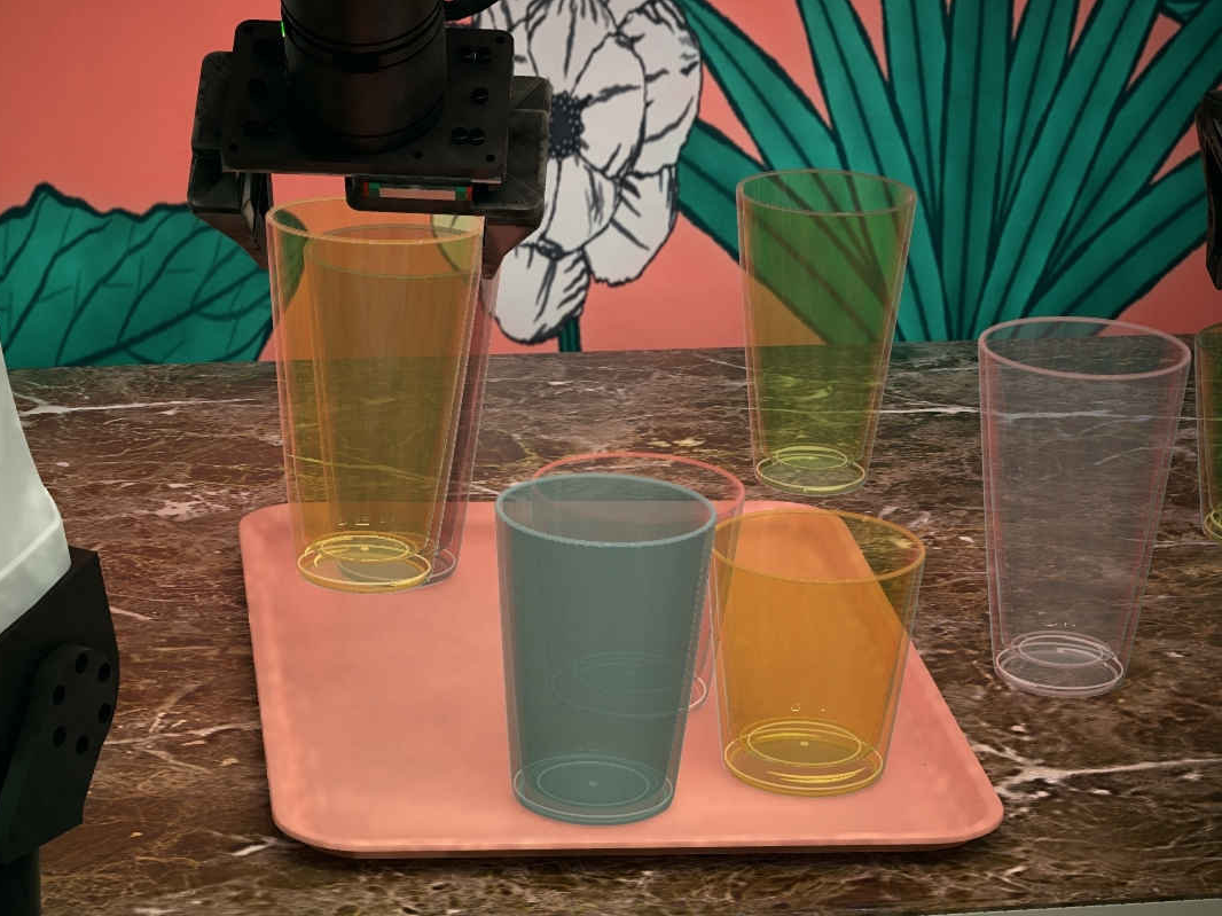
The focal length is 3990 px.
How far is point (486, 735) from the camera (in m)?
1.540
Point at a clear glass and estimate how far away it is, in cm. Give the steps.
Position in the image: (1118, 393)
Opposite edges: (1084, 317), (1084, 697)
Size in the image = 697 − 317 = 380 px
Physical size ≈ 15.5 cm
Distance = focal length × physical size ÷ size in the image = 3990 × 15.5 ÷ 380 = 162.8 cm
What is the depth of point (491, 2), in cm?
140.9
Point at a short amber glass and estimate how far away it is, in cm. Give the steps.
Position in the image: (830, 640)
Opposite edges: (783, 795), (825, 509)
Size in the image = √((825 − 783)² + (795 − 509)²) = 289 px
Physical size ≈ 11.5 cm
Distance = focal length × physical size ÷ size in the image = 3990 × 11.5 ÷ 289 = 158.8 cm
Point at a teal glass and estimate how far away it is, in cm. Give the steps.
Position in the image: (606, 646)
Opposite edges: (605, 473), (605, 826)
Size in the image = 826 − 473 = 353 px
Physical size ≈ 13.3 cm
Distance = focal length × physical size ÷ size in the image = 3990 × 13.3 ÷ 353 = 150.3 cm
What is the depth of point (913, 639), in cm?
166.4
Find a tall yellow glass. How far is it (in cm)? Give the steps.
Position in the image: (382, 276)
Opposite edges: (278, 389), (461, 401)
Size in the image = √((461 − 278)² + (401 − 389)²) = 183 px
Physical size ≈ 6.9 cm
Distance = focal length × physical size ÷ size in the image = 3990 × 6.9 ÷ 183 = 150.4 cm
